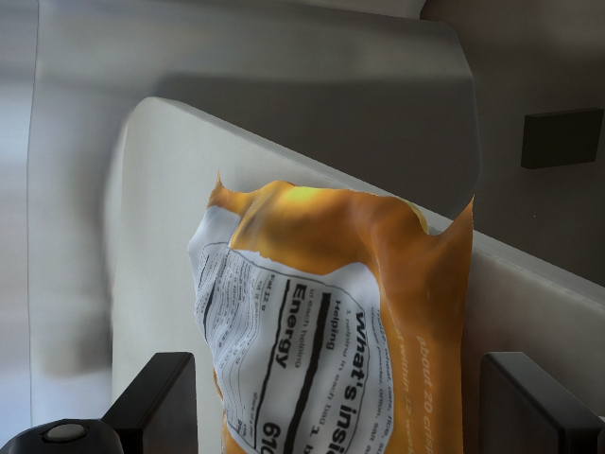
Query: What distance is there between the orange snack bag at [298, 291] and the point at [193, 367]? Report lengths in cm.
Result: 5.0
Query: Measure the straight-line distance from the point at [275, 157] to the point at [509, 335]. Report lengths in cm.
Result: 11.1
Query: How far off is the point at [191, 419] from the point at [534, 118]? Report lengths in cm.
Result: 71.1
